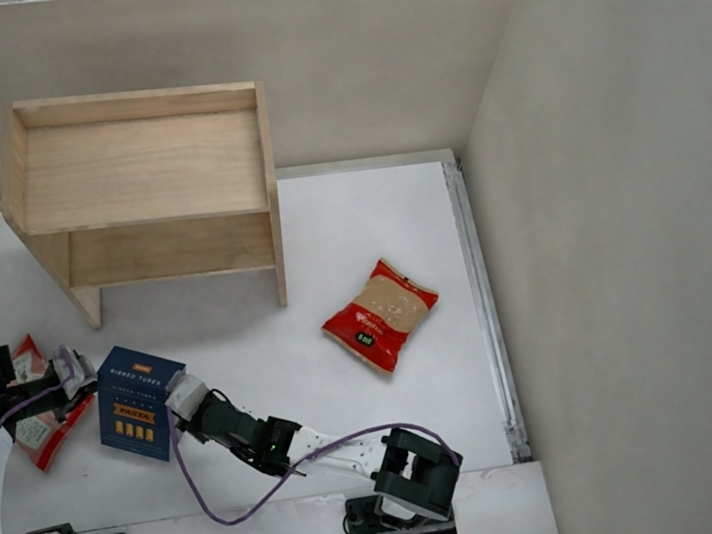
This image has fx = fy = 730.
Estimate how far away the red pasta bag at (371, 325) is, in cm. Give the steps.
Actual size: about 20.1 cm
Opposite edges: (354, 353), (404, 275)
Size in pixels = sqrt((404 - 354)^2 + (353 - 275)^2) = 93 px
Distance from the camera = focal length * actual size / size in pixels = 730 * 20.1 / 93 = 157.8 cm
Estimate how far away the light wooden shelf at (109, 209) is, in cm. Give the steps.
Actual size: about 39.9 cm
Opposite edges: (3, 219), (278, 195)
Size in pixels = sqrt((278 - 3)^2 + (219 - 195)^2) = 276 px
Distance from the camera = focal length * actual size / size in pixels = 730 * 39.9 / 276 = 105.5 cm
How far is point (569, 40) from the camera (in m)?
1.090
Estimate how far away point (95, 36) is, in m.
1.206
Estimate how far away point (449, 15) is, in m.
1.297
